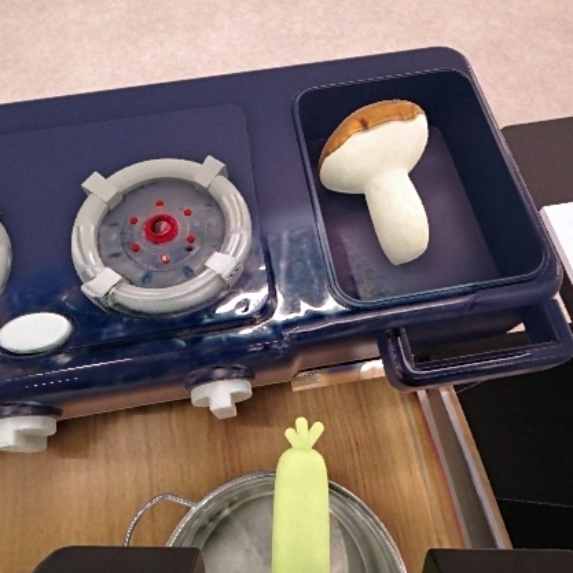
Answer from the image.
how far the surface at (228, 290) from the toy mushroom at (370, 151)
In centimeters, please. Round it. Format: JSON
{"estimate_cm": 10}

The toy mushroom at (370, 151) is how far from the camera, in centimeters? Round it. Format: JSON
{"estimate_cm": 20}

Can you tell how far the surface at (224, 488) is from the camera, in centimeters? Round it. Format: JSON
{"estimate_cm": 15}

